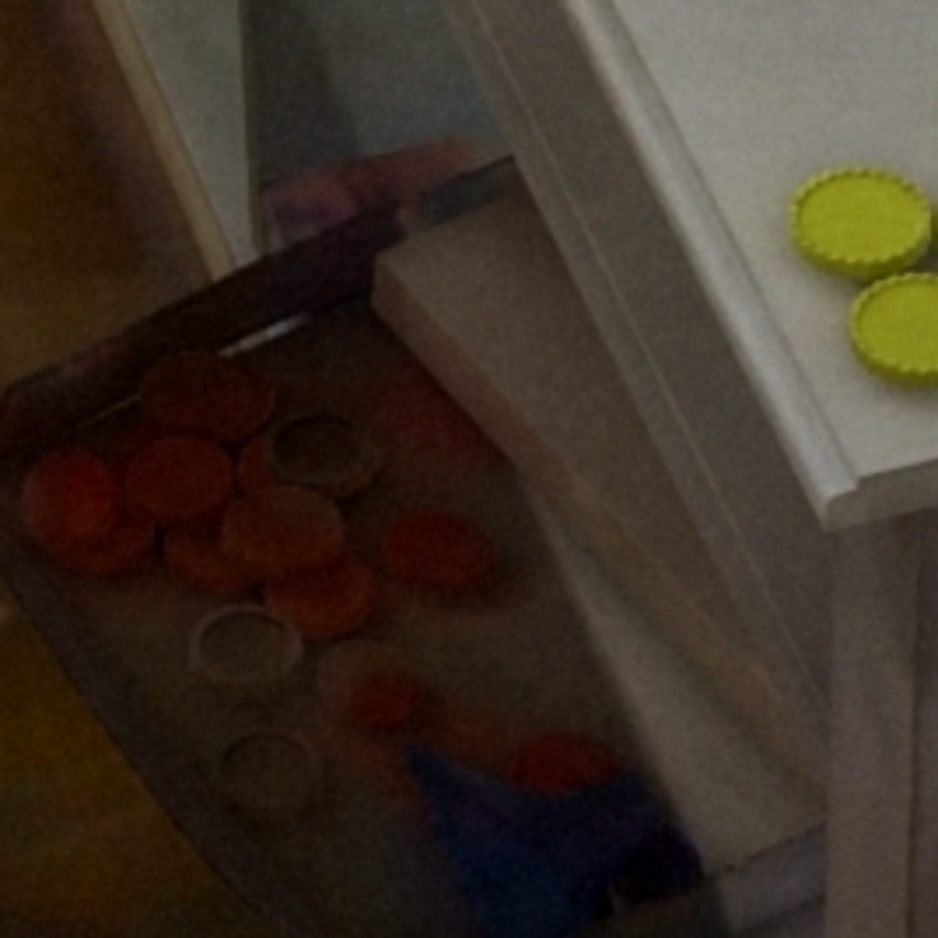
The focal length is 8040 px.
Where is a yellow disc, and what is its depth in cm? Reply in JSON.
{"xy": [859, 215], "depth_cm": 179.1}
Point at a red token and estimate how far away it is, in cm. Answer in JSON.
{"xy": [292, 516], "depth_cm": 230.4}
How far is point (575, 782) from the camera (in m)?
2.227
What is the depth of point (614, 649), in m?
2.273
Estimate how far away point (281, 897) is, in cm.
220.0
